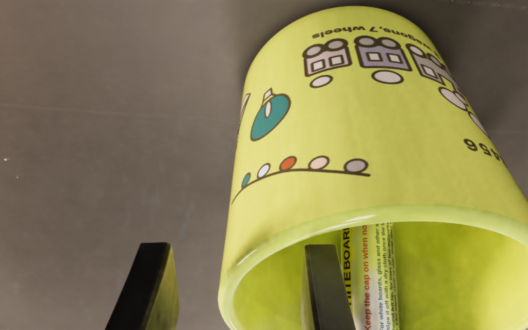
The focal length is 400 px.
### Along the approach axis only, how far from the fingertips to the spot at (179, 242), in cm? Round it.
The spot at (179, 242): 13 centimetres.

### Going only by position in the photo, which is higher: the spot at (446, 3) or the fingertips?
The spot at (446, 3) is higher in the photo.

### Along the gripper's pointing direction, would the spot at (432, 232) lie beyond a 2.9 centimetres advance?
Yes.

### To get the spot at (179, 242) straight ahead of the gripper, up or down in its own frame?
Move the gripper down.

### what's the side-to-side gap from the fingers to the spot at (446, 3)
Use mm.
71 millimetres to the right, roughly.

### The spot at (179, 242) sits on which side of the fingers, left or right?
Going by the photo, left.

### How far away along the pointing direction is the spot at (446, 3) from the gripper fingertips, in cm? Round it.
Around 8 centimetres forward.

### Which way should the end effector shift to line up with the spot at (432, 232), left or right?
Looks like right.

